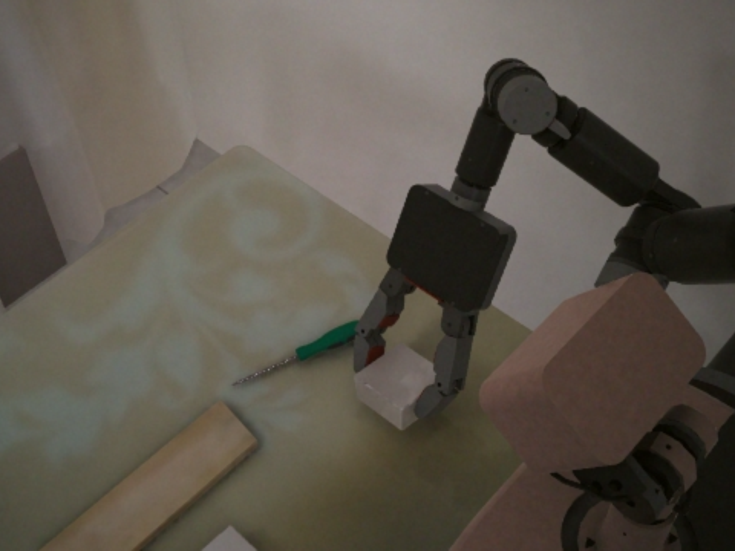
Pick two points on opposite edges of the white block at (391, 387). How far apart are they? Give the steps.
Real span ~ 9.5 cm
Edge pixels: (375, 411), (417, 353)
Span in the image = sqrt((417 - 375)**2 + (411 - 353)**2) = 72 px
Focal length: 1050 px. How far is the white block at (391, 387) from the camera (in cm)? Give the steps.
Depth = focal length * real span / span in the image = 1050 * 9.5 / 72 = 138.5 cm
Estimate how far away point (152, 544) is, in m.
1.29
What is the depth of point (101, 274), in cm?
156.9
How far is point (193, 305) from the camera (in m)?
1.53
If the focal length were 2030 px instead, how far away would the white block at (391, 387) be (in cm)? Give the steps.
Depth = focal length * real span / span in the image = 2030 * 9.5 / 72 = 267.8 cm
